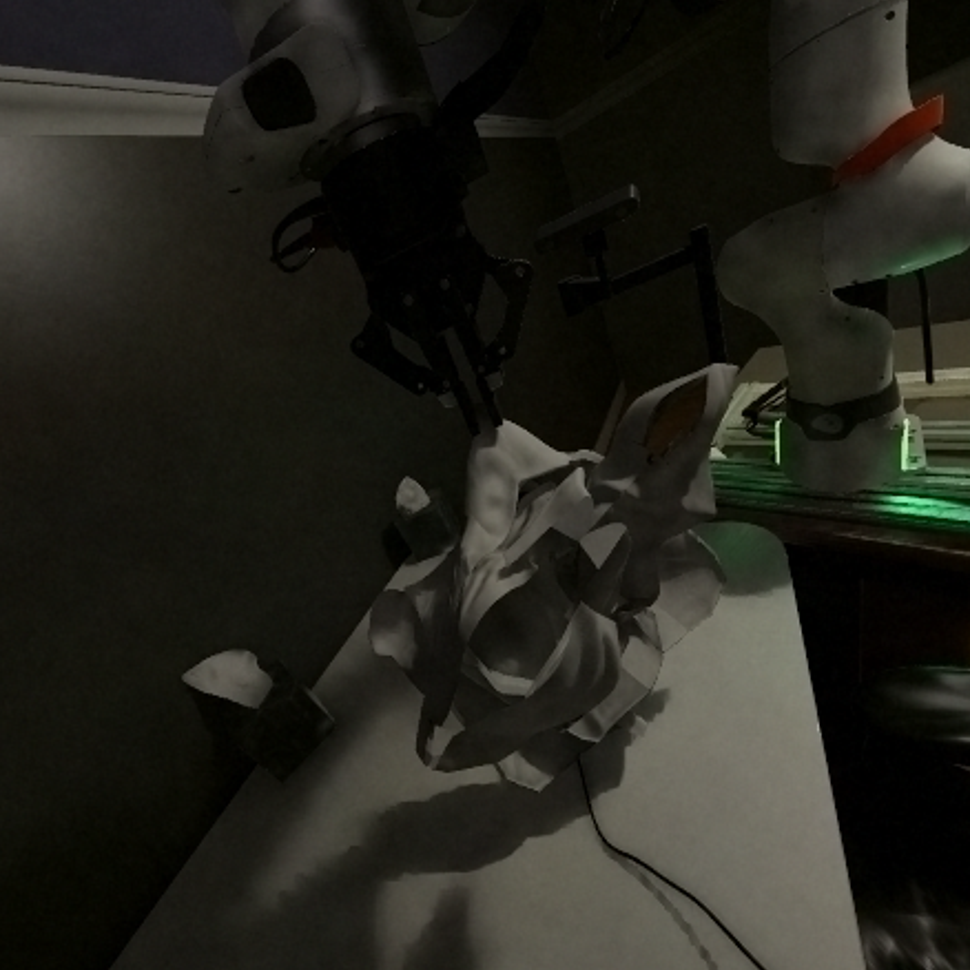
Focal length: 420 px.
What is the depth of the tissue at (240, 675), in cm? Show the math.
Real size ≈ 12.2 cm
Edge pixels: (199, 662), (272, 686)
Size in the image = √((272 - 199)² + (686 - 662)²) = 77 px
Distance = focal length × real size / size in the image = 420 × 12.2 / 77 = 66.5 cm
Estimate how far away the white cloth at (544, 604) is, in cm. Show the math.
Real size ≈ 21.4 cm
Edge pixels: (460, 770), (655, 387)
Size in the image = √((655 - 460)² + (770 - 387)²) = 430 px
Distance = focal length × real size / size in the image = 420 × 21.4 / 430 = 20.9 cm
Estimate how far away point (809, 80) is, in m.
0.435
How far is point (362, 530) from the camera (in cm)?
99.9
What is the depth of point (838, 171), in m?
0.454
